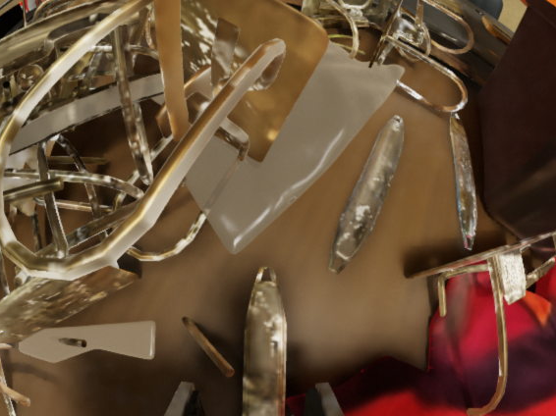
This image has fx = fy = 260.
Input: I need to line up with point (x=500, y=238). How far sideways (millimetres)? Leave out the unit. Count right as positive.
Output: 164
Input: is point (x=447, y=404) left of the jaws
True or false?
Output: False
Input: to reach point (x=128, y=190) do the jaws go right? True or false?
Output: False
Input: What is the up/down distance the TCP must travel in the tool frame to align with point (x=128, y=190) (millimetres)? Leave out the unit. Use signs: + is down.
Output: -68
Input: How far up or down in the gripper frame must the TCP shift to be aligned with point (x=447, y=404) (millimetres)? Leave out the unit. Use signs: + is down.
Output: 25
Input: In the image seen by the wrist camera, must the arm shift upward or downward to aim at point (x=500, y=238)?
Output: up
